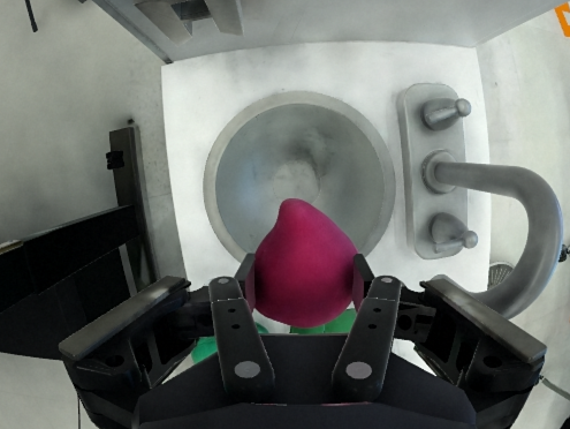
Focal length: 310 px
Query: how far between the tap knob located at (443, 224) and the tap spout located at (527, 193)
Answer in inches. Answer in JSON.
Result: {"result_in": 4}
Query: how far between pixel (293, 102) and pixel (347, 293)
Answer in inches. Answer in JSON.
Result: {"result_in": 7}
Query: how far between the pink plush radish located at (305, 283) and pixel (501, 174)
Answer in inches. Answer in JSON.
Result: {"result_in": 5}
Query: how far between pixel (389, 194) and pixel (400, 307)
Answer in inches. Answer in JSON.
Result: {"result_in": 7}
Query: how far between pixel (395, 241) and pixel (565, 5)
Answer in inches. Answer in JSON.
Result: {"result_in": 49}
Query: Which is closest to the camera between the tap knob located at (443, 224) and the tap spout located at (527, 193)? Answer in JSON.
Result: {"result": "tap spout"}
